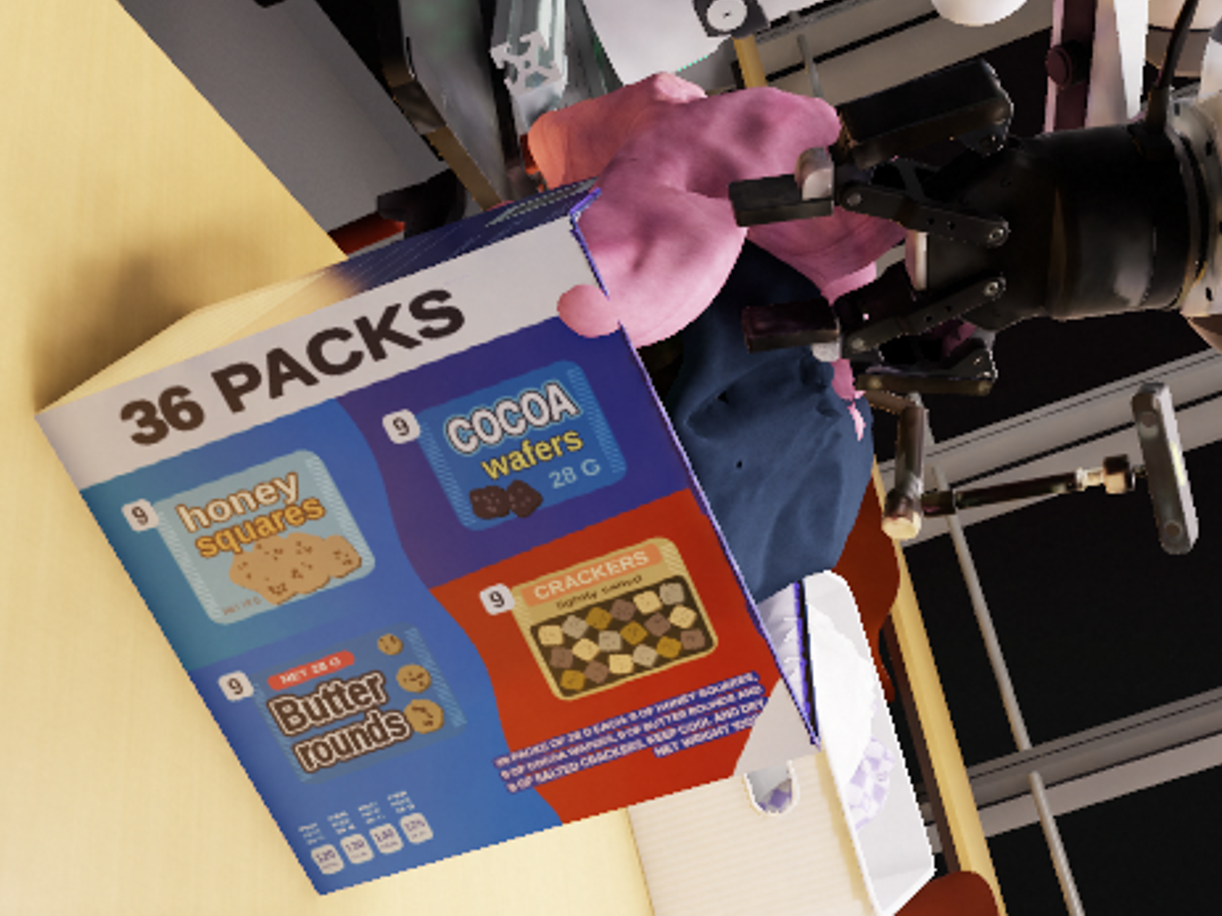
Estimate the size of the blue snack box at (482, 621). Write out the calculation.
Real size ≈ 26.0 cm
Edges: (304, 274), (583, 817)
Apparent size = √((583 - 304)² + (817 - 274)²) = 610 px
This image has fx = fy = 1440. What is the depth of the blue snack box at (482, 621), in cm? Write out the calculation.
Distance = focal length · real size / apparent size = 1440 · 26.0 / 610 = 61.4 cm
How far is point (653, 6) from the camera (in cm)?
123.8
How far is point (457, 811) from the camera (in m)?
0.623
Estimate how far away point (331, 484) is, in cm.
56.3
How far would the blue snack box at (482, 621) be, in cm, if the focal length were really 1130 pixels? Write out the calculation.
Distance = focal length · real size / apparent size = 1130 · 26.0 / 610 = 48.2 cm
